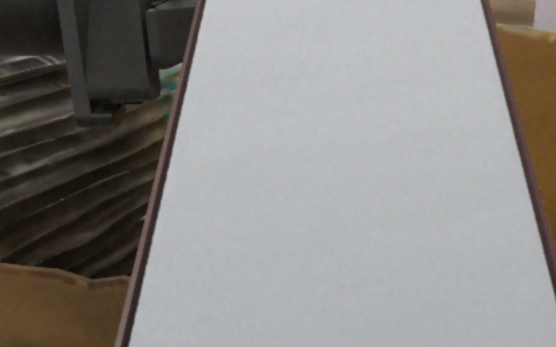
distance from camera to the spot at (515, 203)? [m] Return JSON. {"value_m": 0.129}
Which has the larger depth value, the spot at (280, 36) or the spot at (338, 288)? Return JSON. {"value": "spot at (280, 36)"}
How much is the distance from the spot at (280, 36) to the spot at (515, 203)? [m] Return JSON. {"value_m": 0.072}
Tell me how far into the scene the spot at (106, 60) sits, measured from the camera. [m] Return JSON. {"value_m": 0.259}
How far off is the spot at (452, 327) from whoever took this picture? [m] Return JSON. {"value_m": 0.111}
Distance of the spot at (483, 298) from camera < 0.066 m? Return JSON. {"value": false}
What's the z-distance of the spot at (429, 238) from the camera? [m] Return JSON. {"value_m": 0.125}
